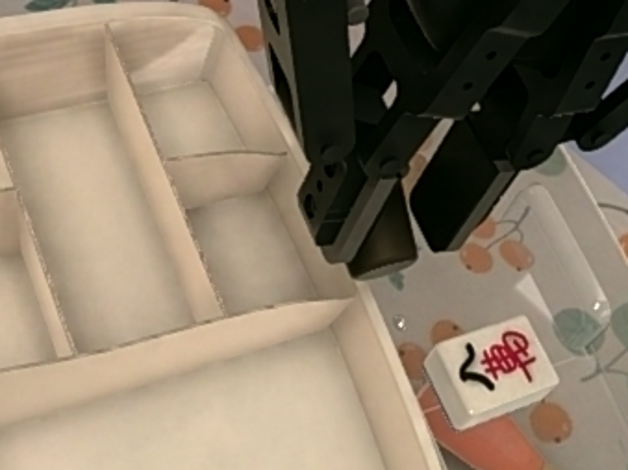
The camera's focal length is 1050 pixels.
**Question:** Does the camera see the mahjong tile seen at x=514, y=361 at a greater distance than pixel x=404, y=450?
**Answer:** yep

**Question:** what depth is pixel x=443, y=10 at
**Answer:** 21.5 cm

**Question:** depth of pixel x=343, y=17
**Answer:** 20.4 cm

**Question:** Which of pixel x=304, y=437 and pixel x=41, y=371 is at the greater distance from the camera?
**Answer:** pixel x=304, y=437

